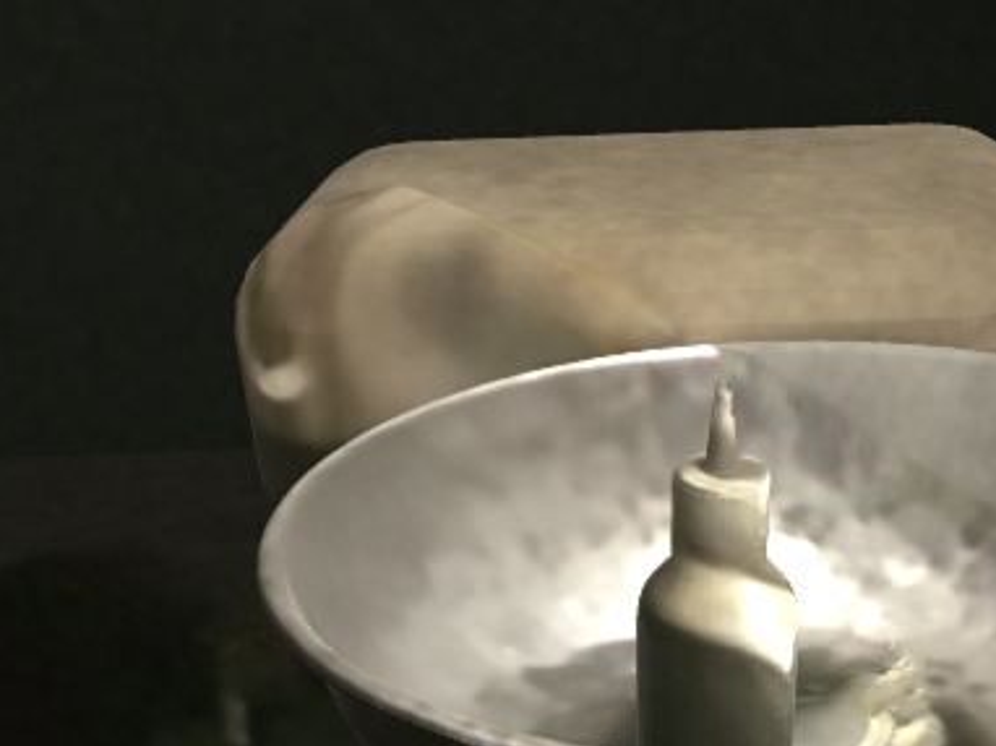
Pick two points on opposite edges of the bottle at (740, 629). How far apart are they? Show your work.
Real size ≈ 4.5 cm
Edge pixels: (636, 629), (797, 629)
Size in pixels = 797 - 636 = 161 px
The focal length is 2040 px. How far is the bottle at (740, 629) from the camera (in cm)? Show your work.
Distance from the camera = focal length · real size / size in pixels = 2040 · 4.5 / 161 = 57.0 cm
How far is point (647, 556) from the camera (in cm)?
75.1
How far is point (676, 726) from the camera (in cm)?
58.0
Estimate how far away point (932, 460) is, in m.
0.737
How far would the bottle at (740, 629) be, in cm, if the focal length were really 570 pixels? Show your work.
Distance from the camera = focal length · real size / size in pixels = 570 · 4.5 / 161 = 15.9 cm
